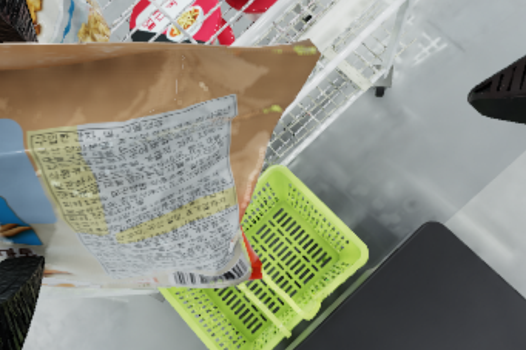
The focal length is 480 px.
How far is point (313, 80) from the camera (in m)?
0.743
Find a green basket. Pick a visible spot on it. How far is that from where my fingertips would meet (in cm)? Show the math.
Where the fingertips would meet: pixel (47, 160), depth ≈ 19.7 cm
Green basket: pixel (253, 341), depth ≈ 105.0 cm
Forward = object depth - fingertip depth = 105.0 - 19.7 = 85.3 cm
Right of the fingertips ≈ 12.8 cm
Down from the fingertips ≈ 33.0 cm
Total distance = √(forward² + right² + down²) = √(85.3² + 12.8² + 33.0²) = 92.4 cm
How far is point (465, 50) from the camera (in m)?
1.090
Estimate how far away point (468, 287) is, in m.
0.790
